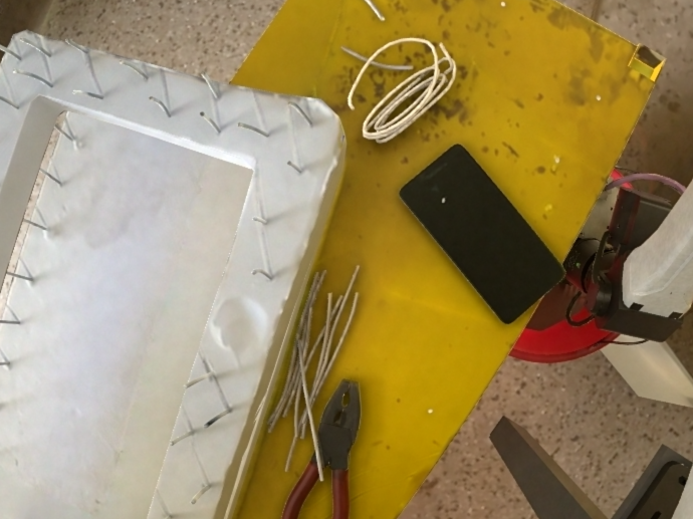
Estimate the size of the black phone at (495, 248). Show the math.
Physical span ≈ 14.5 cm
Opposite edges: (427, 166), (538, 301)
Apparent span = √((538 − 427)² + (301 − 166)²) = 175 px
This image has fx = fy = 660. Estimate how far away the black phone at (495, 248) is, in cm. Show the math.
Depth = focal length × physical span ÷ apparent span = 660 × 14.5 ÷ 175 = 54.7 cm
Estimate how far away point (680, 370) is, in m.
0.71
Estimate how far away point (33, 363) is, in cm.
52.4
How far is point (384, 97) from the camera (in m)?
0.56
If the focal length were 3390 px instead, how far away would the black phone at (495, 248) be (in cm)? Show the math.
Depth = focal length × physical span ÷ apparent span = 3390 × 14.5 ÷ 175 = 280.9 cm
